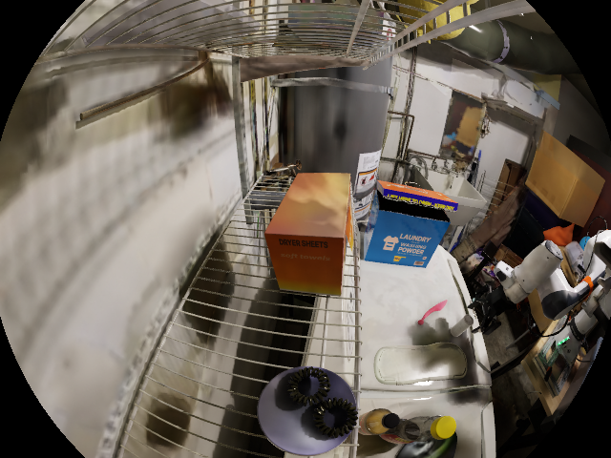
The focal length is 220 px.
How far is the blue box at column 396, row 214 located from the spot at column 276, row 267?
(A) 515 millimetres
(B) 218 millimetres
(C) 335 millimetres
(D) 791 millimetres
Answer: A
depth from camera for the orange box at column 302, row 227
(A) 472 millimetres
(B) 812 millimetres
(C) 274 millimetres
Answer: C
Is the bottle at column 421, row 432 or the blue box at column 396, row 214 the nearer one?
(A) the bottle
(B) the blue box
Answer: A
